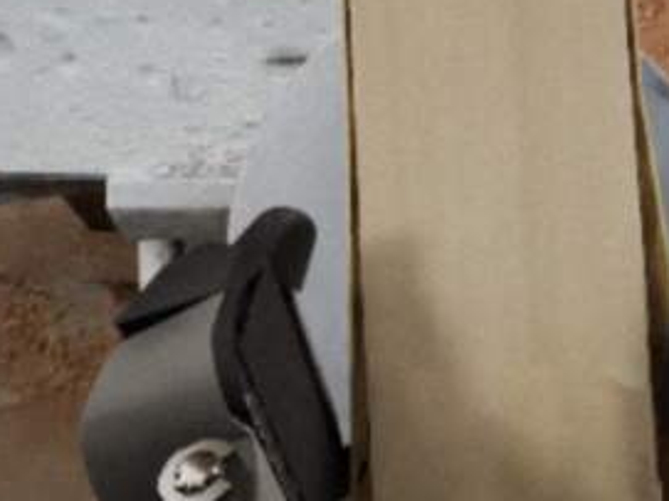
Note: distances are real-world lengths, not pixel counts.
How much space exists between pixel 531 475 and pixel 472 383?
0.019 metres

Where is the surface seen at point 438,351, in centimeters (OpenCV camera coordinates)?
(1.9, 1.8, 12.1)

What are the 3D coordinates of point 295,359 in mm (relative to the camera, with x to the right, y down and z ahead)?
(-5, 17, 110)

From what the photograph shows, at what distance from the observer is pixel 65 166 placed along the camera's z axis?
0.971 ft

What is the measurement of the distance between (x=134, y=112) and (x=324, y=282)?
158 millimetres

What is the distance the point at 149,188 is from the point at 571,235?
8.63 inches

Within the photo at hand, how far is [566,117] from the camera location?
0.117 metres

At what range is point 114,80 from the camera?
303mm

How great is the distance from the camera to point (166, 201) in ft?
0.993

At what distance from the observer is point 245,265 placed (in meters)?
0.099

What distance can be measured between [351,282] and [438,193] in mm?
23

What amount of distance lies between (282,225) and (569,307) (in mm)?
52

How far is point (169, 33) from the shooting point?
0.310 m

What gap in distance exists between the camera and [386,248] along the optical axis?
0.408 ft

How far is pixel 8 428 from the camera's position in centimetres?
97.6

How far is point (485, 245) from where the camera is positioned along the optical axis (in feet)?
0.393

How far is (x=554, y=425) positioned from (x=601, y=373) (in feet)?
0.041

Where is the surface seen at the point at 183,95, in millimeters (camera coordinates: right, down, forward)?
(-59, -65, 308)
